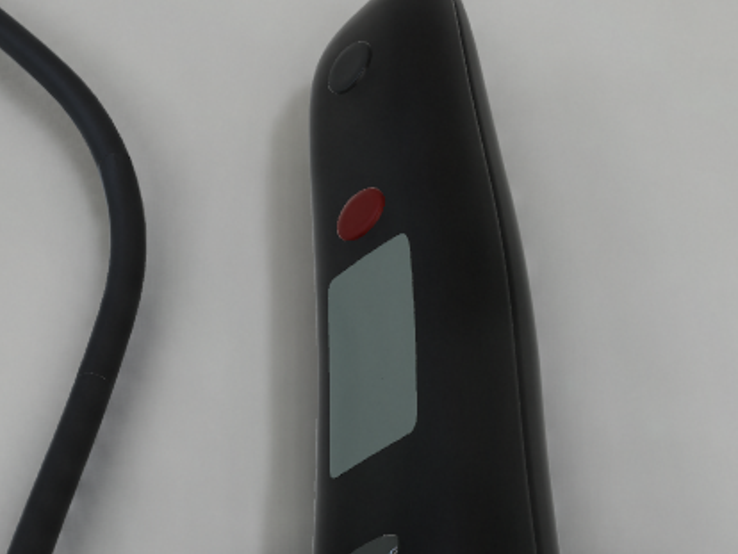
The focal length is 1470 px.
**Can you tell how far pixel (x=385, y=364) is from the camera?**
About 147 mm from the camera.

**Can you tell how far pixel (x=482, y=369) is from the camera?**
About 142 mm from the camera.

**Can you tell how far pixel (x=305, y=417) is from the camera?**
About 173 mm from the camera.

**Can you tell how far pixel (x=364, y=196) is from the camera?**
About 164 mm from the camera.

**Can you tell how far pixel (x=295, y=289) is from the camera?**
About 188 mm from the camera.

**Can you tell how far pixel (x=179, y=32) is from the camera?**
About 225 mm from the camera.

